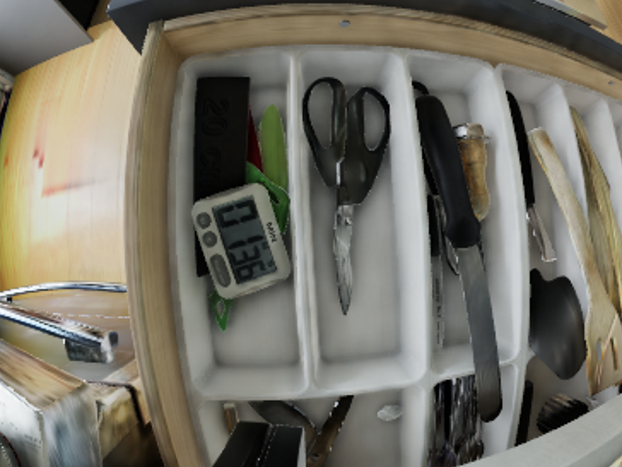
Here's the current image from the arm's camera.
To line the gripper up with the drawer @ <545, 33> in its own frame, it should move 20.7 cm to the right and 24.8 cm up.
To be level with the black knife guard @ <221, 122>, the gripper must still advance 17.0 cm.
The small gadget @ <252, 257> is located 18.9 cm from the end effector's fingertips.
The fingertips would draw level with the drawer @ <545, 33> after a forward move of 12.3 cm.
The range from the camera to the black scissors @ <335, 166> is 24.5 cm.
